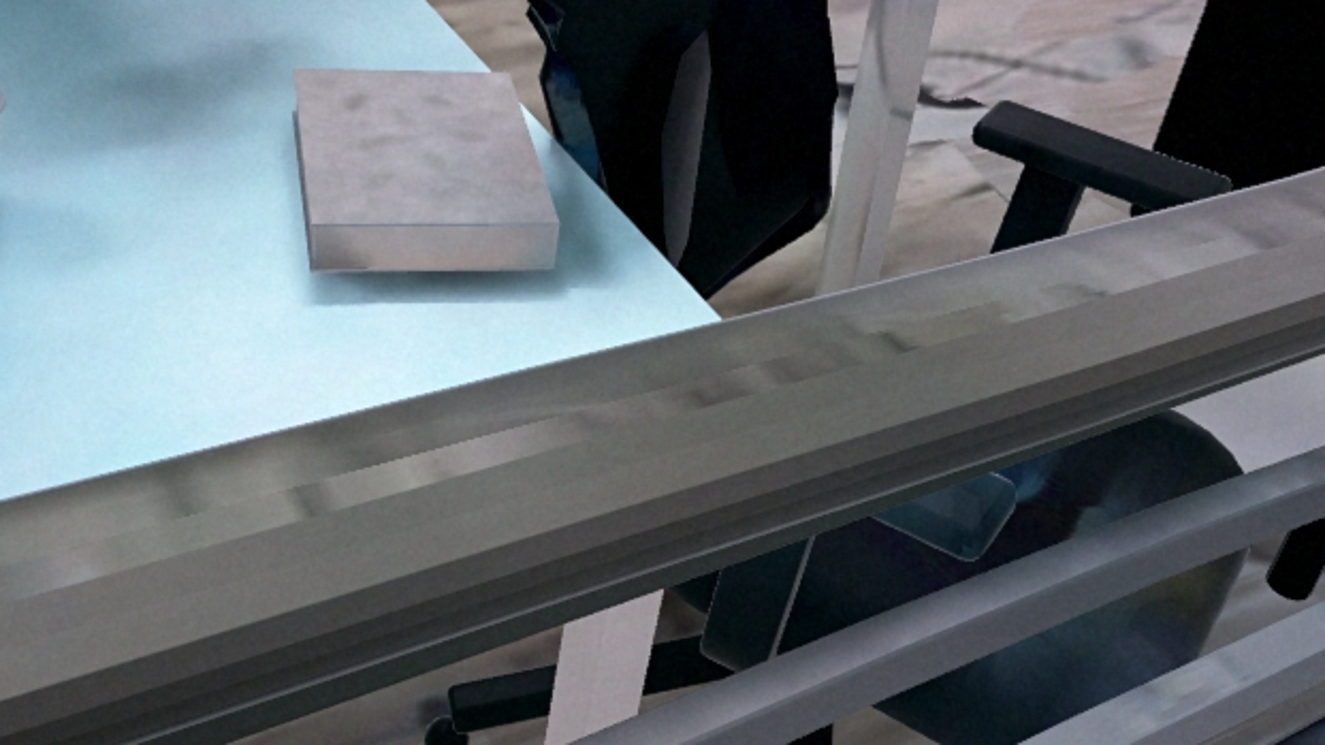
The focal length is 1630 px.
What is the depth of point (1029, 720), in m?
1.282
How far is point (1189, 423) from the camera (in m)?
1.610
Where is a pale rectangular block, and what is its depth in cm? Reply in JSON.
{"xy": [400, 133], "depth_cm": 119.8}
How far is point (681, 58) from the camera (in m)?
1.359
